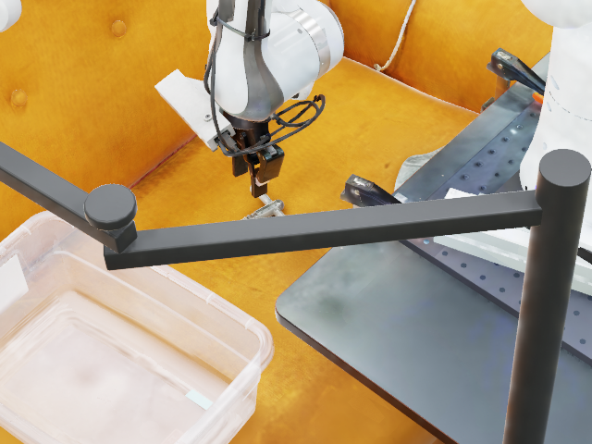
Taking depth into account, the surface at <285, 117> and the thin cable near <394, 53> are 0.20 metres apart.
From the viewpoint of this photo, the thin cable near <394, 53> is 2.11 metres away.
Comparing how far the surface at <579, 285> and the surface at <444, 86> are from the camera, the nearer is the surface at <579, 285>.
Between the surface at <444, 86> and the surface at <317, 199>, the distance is 0.30 metres.
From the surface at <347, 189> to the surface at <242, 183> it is 0.49 metres.
